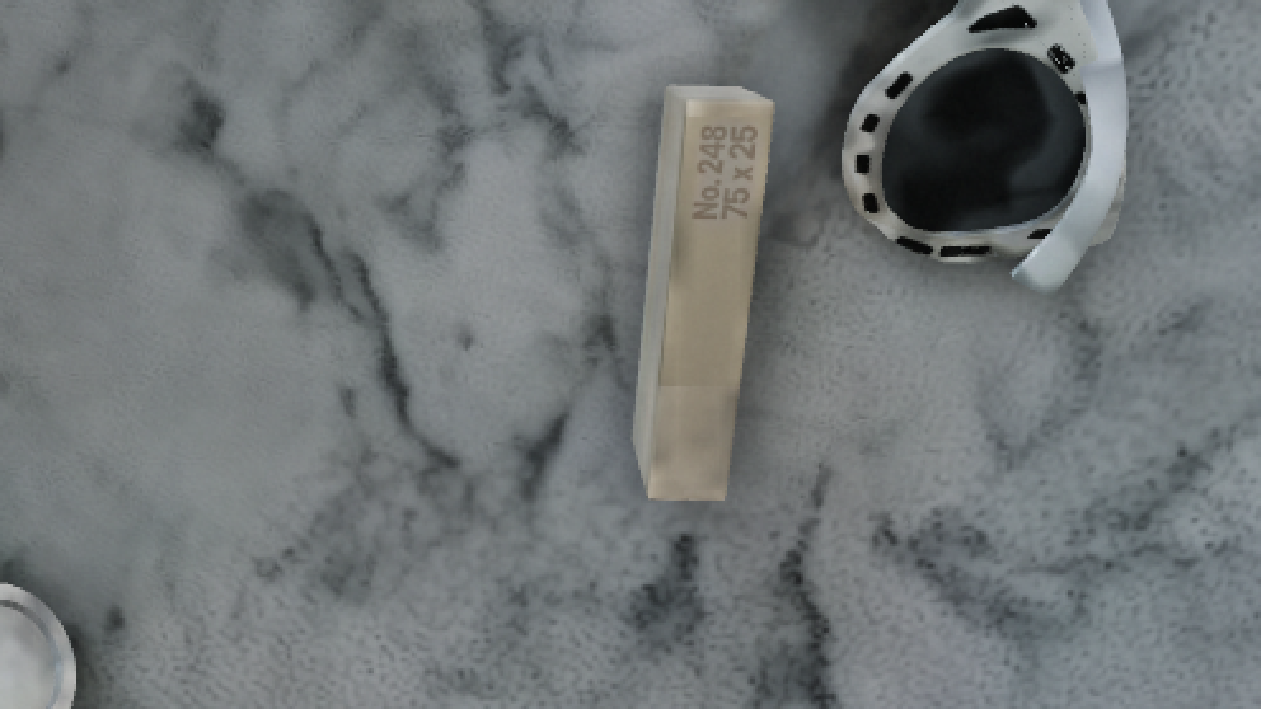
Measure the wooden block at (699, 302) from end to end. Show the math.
Physical size: about 7.6 cm
Edges: (679, 500), (721, 86)
Size in the image = sqrt((721 - 679)^2 + (500 - 86)^2) = 416 px
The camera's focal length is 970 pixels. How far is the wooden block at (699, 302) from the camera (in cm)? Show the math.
Depth = focal length * physical size / size in the image = 970 * 7.6 / 416 = 17.7 cm
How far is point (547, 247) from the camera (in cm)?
19.3
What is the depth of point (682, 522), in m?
0.211
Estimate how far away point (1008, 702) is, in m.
0.226
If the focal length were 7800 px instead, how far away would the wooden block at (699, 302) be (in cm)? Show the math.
Depth = focal length * physical size / size in the image = 7800 * 7.6 / 416 = 142.5 cm
